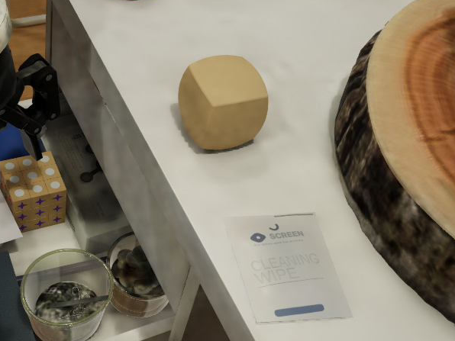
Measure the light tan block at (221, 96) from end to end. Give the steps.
Real size ≈ 6.7 cm
Edges: (211, 56), (234, 146)
Size in the image = sqrt((234 - 211)^2 + (146 - 56)^2) = 93 px
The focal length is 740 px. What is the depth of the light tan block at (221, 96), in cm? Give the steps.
Depth = focal length * real size / size in the image = 740 * 6.7 / 93 = 53.3 cm
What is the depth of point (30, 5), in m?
1.825
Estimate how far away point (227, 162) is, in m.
0.542
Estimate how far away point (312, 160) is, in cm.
55.6
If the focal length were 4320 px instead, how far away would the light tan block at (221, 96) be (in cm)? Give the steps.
Depth = focal length * real size / size in the image = 4320 * 6.7 / 93 = 311.2 cm
